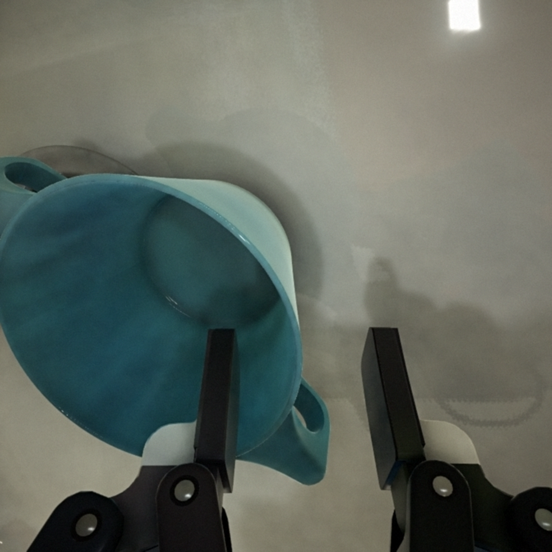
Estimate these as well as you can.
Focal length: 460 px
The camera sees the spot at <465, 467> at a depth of four inches.
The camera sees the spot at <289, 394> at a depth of five inches.
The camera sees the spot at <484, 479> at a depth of four inches.
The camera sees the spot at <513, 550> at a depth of four inches.
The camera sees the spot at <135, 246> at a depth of eight inches.
